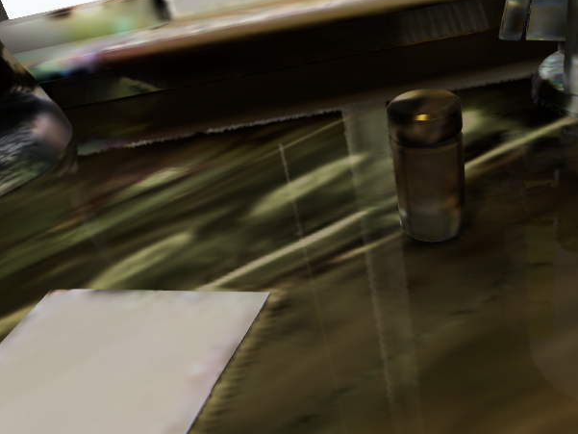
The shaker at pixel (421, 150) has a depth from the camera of thirty-five centimetres.
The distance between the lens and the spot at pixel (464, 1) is seventy centimetres.
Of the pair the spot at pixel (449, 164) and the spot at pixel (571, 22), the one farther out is the spot at pixel (571, 22).
